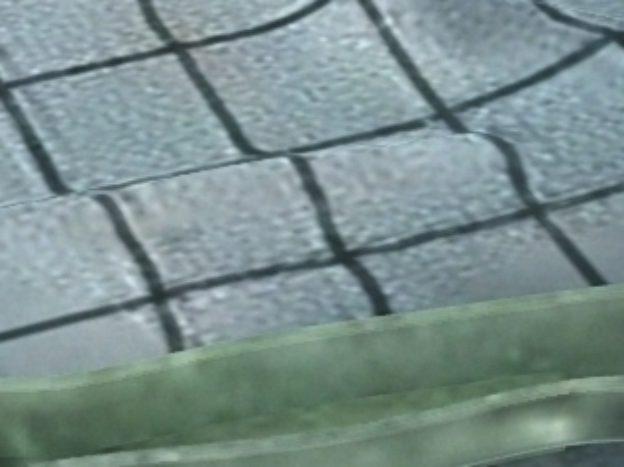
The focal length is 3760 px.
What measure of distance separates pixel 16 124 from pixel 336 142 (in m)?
0.06

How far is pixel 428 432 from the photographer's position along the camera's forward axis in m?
0.62

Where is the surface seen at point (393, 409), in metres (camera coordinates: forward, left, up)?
(0.641, -0.014, -0.030)

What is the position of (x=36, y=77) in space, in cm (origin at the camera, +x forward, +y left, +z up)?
(74.9, 5.5, 3.1)

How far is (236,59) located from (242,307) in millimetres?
88

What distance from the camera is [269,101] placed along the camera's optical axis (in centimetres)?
73.8

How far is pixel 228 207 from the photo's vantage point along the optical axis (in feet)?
2.31

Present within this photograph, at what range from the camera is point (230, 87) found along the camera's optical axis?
743 mm

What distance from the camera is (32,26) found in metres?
0.77

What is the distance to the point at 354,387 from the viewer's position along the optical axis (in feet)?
2.11

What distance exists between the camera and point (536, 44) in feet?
2.44

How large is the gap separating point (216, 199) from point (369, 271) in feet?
0.12

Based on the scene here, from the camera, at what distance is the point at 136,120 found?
2.408 feet

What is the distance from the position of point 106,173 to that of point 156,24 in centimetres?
5.7

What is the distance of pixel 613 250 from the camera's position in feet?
2.26

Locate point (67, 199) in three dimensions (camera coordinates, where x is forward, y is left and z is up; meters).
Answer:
(0.705, 0.046, 0.006)

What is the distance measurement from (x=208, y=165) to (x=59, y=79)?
0.155ft
